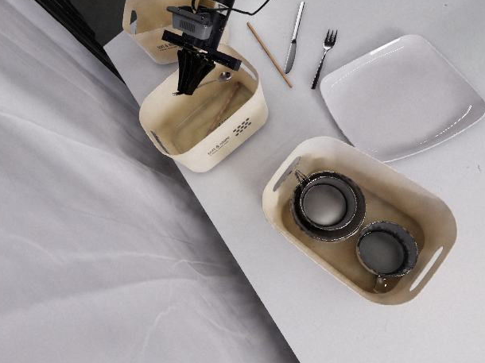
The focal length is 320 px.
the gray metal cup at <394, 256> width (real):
8.8 centimeters
